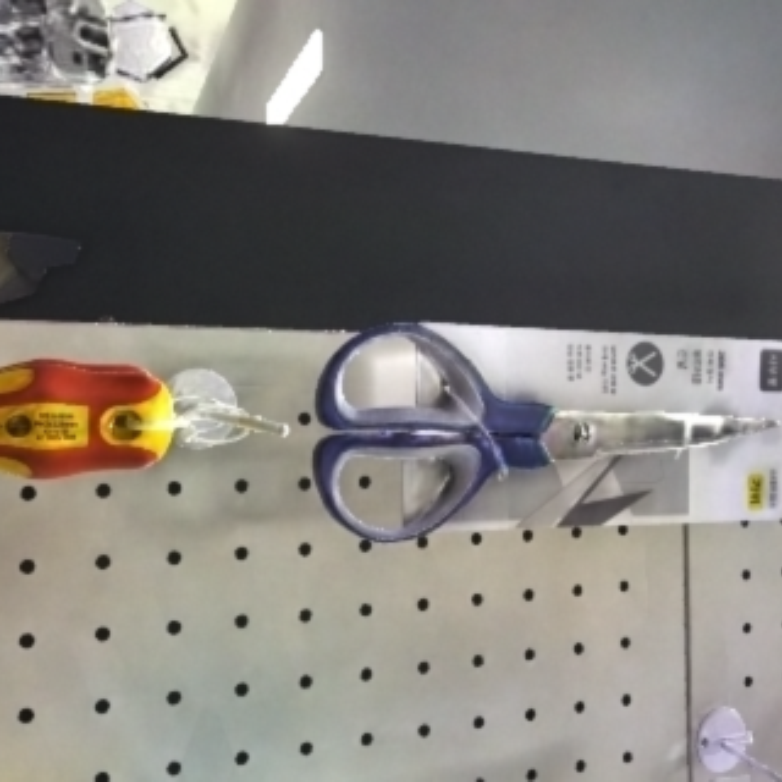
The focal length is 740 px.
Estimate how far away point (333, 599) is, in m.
0.332
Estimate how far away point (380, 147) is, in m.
0.402
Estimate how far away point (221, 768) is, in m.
0.314
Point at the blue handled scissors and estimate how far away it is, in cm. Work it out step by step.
Pixel: (749, 448)
Edges: (597, 332), (597, 525)
Size in the image = 525 - 332 = 193 px
True size: about 7.2 cm
Distance = focal length * true size / size in the image = 740 * 7.2 / 193 = 27.6 cm
